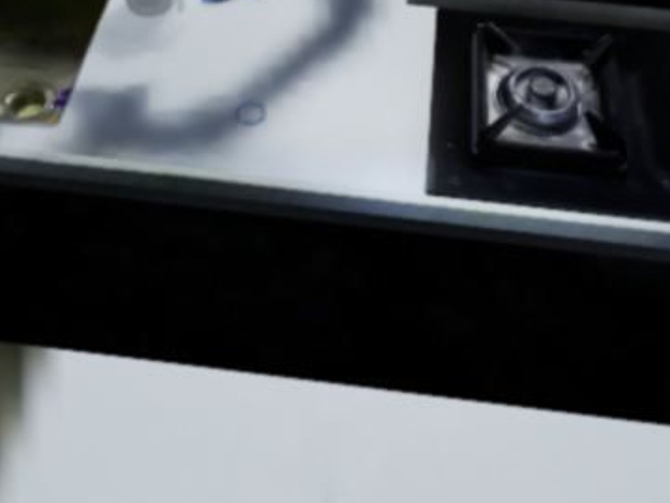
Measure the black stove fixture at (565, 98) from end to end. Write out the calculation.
True span: about 22.1 cm
Endpoints: (471, 88), (622, 105)
Span in pixels = sqrt((622 - 471)^2 + (105 - 88)^2) = 152 px
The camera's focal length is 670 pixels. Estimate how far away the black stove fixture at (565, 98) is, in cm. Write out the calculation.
Depth = focal length * true span / span in pixels = 670 * 22.1 / 152 = 97.4 cm
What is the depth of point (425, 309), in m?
1.680
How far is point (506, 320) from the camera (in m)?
1.670
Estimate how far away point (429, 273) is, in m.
1.732
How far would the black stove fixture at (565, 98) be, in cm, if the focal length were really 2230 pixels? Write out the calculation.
Depth = focal length * true span / span in pixels = 2230 * 22.1 / 152 = 324.2 cm
